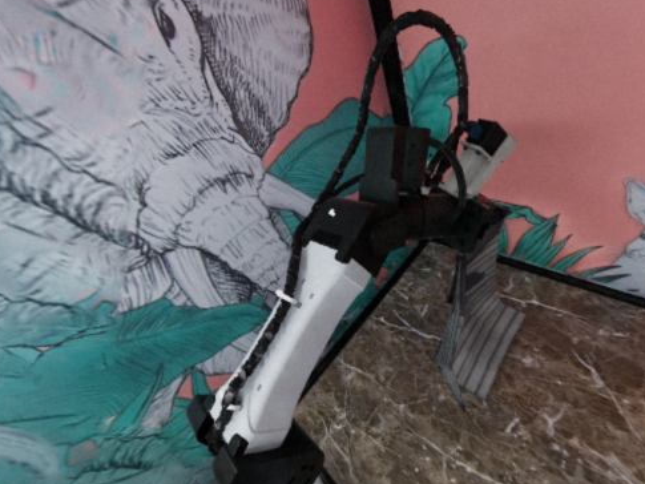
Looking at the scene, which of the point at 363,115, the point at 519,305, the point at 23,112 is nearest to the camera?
the point at 363,115

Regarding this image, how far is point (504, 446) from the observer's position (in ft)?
1.345

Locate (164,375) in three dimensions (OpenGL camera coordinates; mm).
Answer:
(-285, -258, -503)

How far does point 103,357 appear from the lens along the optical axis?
440 millimetres

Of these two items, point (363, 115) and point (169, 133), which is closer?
point (363, 115)

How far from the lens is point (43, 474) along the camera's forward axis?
432 mm

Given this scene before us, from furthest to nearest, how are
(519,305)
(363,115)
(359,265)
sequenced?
(519,305) > (363,115) > (359,265)

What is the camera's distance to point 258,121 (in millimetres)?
487

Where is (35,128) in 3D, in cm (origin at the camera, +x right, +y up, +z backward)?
(-30.9, 12.0, -35.0)

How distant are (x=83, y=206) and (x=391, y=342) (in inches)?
26.06

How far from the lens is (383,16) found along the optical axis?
544 millimetres

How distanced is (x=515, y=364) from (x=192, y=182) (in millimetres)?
739

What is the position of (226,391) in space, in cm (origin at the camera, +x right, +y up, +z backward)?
(-7.2, -12.2, -20.5)

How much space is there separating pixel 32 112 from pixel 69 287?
21.3 centimetres

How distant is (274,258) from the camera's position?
1.899 feet

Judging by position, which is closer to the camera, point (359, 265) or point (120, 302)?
point (359, 265)

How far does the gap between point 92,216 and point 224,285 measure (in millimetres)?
212

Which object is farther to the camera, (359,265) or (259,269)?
(259,269)

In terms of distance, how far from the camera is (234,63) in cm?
44.5

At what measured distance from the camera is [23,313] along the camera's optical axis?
0.378m

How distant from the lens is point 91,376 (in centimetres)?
43.7

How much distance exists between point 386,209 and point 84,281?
16.93 inches

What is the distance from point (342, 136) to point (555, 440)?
29.39 inches
